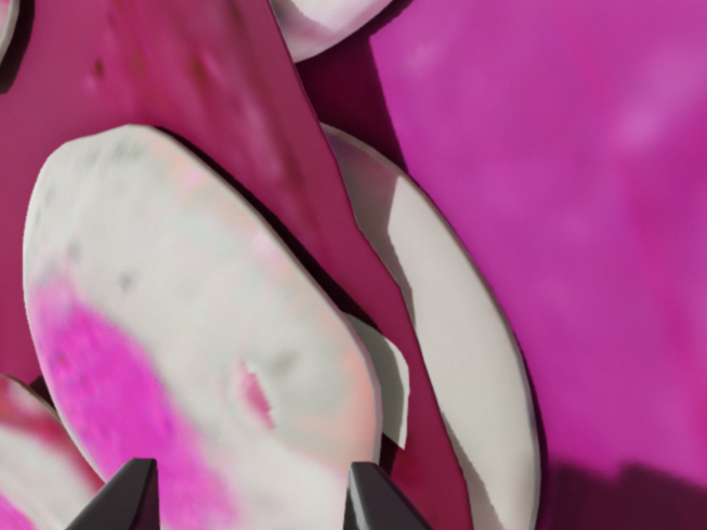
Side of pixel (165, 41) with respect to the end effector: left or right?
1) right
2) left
2) left
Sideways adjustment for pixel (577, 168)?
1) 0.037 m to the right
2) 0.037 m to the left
1) 0.037 m to the right
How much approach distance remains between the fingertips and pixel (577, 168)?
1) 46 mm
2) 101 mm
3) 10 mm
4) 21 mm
4) 21 mm
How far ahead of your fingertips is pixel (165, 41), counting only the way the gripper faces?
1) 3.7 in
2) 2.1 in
2) 2.1 in
